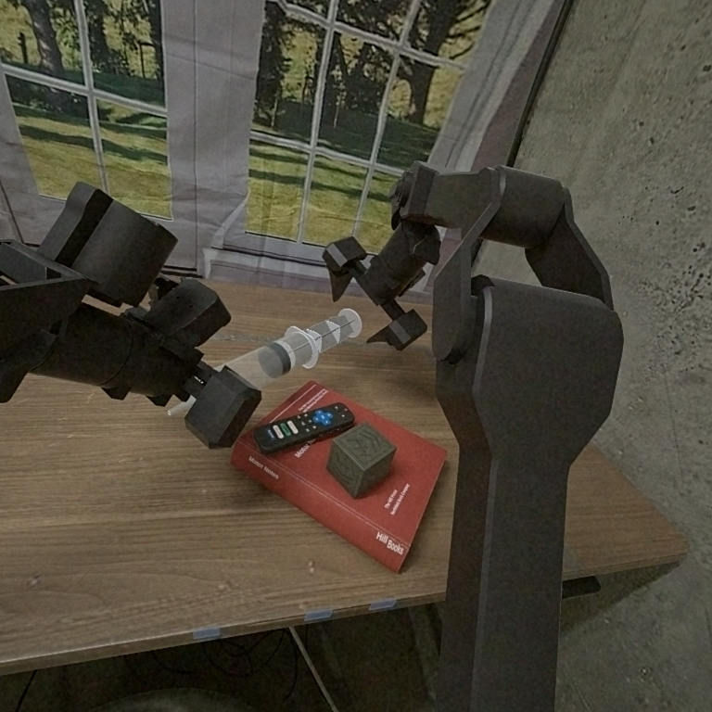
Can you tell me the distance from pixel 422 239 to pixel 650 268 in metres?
0.439

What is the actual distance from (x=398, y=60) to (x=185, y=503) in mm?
852

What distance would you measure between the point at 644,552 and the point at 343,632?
2.975 feet

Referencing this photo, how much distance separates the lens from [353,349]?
0.719 meters

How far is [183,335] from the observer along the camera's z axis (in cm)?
29.3

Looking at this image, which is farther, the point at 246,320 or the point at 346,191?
the point at 346,191

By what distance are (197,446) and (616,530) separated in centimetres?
57.9

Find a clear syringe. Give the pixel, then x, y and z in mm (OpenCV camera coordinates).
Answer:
(250,368), at (-123, 15, 401)

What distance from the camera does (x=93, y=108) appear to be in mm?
608

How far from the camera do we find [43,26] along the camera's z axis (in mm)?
541

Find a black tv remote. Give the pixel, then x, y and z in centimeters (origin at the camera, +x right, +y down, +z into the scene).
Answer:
(322, 426), at (-4.4, 9.1, 44.1)

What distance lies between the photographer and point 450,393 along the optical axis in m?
0.171

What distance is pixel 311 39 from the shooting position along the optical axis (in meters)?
0.632

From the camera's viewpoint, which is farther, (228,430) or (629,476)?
(629,476)

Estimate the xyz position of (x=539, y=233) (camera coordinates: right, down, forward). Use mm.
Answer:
(105, -70, 196)

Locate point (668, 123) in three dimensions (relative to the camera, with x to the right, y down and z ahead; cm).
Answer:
(49.1, -36.4, 53.8)

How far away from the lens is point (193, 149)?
26.81 inches

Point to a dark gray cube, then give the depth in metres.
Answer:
(355, 452), 0.374 metres

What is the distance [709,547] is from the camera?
0.468m

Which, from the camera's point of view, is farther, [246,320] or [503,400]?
[246,320]
